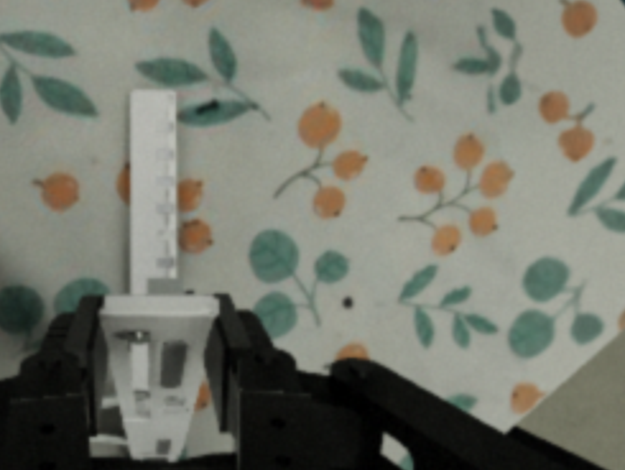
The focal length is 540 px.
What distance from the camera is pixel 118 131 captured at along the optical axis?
1.066 ft

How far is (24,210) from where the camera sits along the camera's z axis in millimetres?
305

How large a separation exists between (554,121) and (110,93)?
0.974ft

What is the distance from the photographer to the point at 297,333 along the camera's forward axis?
364mm

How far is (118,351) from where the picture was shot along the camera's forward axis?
0.148 m

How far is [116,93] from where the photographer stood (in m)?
0.324

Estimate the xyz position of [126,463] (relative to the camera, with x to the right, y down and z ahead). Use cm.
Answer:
(-2.9, 3.5, 7.8)

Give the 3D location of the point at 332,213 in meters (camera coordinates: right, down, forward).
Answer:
(0.009, -0.013, 0.372)

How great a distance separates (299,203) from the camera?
0.364m

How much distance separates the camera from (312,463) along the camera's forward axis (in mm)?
75

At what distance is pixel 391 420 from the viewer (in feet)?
0.327

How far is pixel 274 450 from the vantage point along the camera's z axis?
0.076 m

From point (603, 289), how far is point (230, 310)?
0.368 meters

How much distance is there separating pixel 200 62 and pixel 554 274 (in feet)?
0.919

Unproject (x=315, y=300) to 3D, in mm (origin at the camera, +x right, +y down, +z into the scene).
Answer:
(-2, 44, 368)
